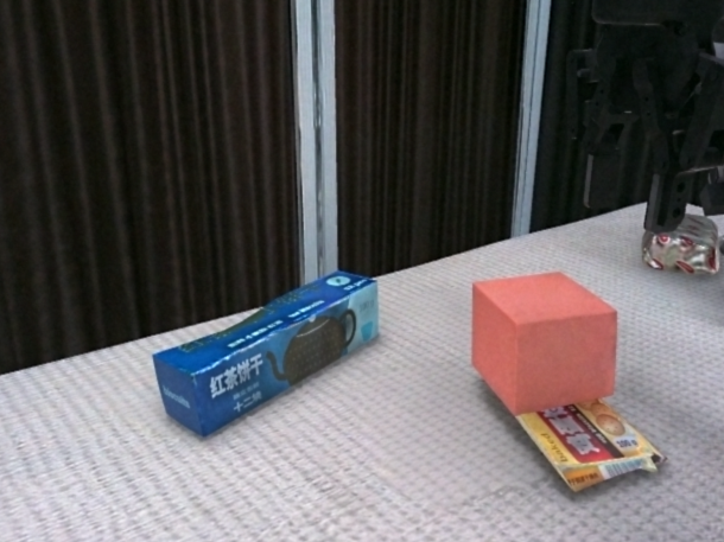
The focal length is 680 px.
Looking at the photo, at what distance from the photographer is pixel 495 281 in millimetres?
493

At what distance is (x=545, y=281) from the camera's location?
493mm

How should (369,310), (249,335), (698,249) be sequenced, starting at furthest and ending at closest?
(698,249) > (369,310) > (249,335)

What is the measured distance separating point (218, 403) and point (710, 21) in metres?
0.384

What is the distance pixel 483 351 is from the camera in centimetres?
49.2

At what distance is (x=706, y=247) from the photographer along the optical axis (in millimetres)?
758

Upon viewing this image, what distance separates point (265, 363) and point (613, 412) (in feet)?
0.816

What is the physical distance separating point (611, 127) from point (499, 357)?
0.176 meters

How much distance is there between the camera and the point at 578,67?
462mm

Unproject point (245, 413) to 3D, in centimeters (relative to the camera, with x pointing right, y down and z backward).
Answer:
(-8.5, 10.3, -49.0)

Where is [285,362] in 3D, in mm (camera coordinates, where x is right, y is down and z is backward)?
(-59, 70, -518)

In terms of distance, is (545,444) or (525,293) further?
(525,293)

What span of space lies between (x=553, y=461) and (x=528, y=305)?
0.336 feet

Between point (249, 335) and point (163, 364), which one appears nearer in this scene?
point (163, 364)

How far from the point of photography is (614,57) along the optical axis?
0.416m

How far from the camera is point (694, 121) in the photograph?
374 millimetres

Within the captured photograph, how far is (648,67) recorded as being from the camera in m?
0.393
